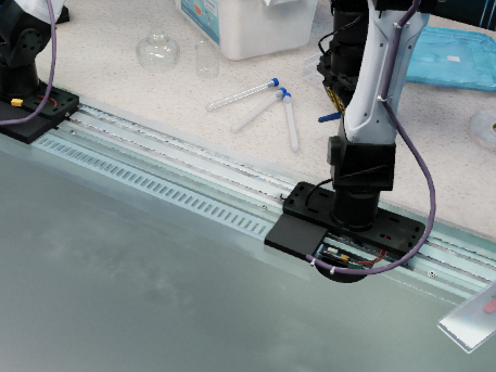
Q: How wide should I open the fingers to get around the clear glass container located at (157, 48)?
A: 77 millimetres.
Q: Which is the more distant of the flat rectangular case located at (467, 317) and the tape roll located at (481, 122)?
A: The tape roll.
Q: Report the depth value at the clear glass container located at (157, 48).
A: 1186 millimetres.
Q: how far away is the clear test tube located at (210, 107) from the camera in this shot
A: 1120 millimetres.
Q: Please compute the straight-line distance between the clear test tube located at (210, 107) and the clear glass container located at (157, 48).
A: 170 millimetres.
